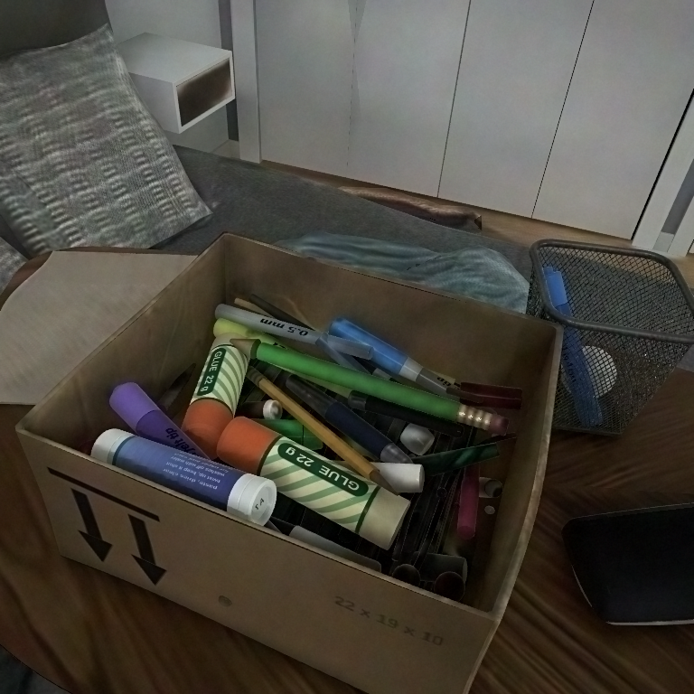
The estimated depth of the green pencil seen at (386, 389) from the camera is 37.4 cm.
The yellow pencil seen at (367, 466) appears at a camera distance of 31.2 cm.
Comparing the glue stick seen at (214, 383) and the wire mesh basket seen at (610, 423), the more distant object is the wire mesh basket.
Measured point to point, the yellow pencil seen at (367, 466) and the wire mesh basket seen at (610, 423) are 22.0 cm apart.
The spot at pixel (62, 58) appears at a camera distance of 126.9 cm.
